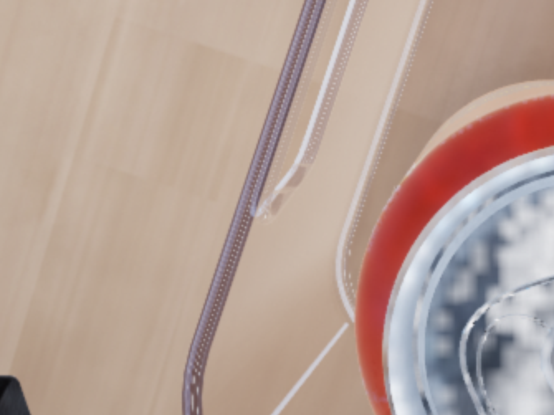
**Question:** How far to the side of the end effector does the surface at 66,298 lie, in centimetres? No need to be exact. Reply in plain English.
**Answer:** Close to 9 centimetres to the left.

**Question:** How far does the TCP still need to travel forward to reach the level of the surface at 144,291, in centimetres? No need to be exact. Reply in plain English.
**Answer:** I'd say 12 centimetres.

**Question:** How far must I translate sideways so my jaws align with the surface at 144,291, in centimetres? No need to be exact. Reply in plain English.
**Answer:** About 7 centimetres to the left.

